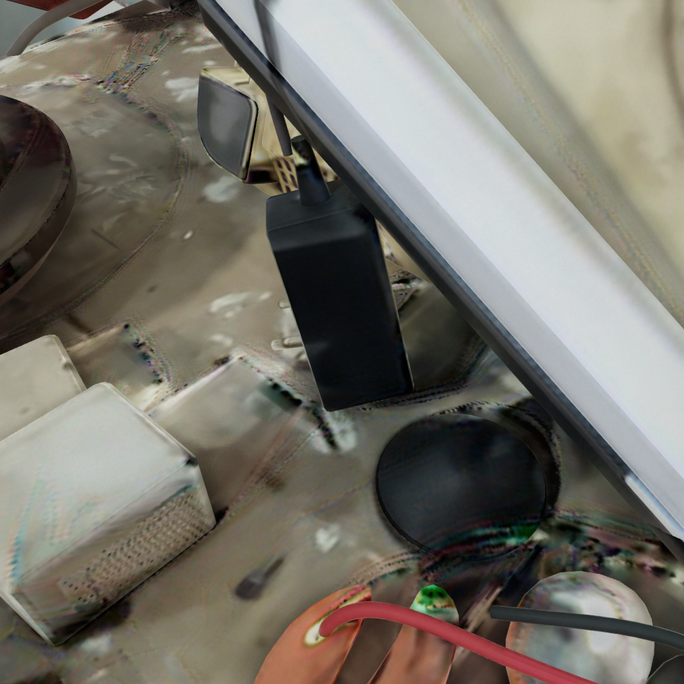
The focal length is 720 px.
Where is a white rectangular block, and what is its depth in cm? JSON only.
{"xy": [61, 518], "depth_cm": 20.3}
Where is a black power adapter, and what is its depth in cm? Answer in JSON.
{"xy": [349, 312], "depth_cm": 23.4}
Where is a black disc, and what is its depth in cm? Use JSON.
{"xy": [489, 499], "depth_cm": 23.7}
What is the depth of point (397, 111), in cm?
17.7
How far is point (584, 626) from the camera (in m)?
0.175
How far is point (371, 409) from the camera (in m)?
0.276
